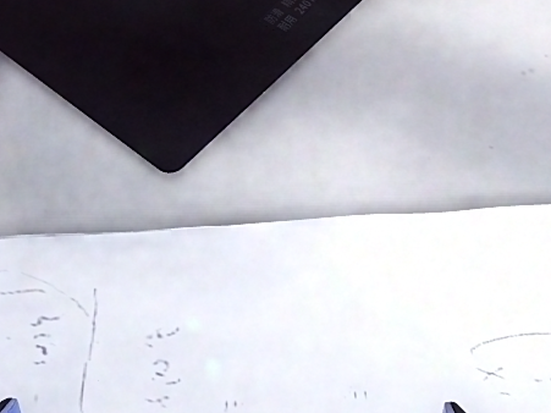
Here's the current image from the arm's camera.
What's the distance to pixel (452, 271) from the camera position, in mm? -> 174 mm
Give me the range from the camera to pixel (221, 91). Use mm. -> 228 mm
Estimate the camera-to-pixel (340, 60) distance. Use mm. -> 241 mm
